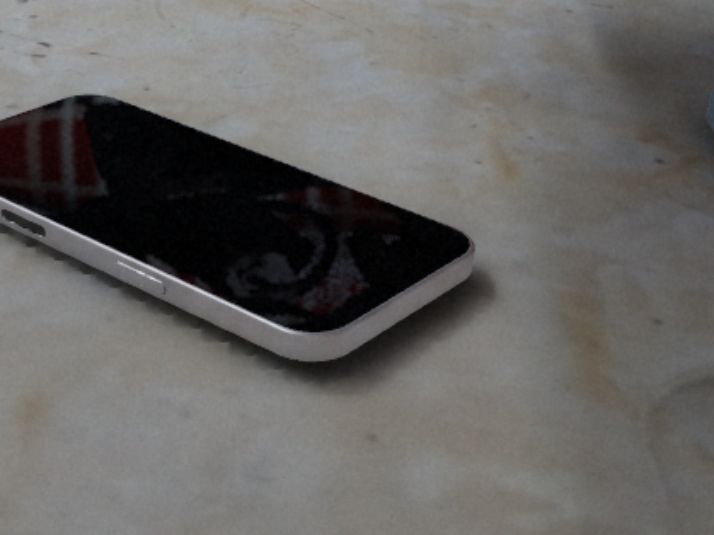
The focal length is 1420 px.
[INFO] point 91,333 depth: 13.1 inches
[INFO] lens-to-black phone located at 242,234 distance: 14.1 inches
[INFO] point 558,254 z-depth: 15.1 inches
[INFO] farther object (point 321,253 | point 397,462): point 321,253
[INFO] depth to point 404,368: 12.9 inches
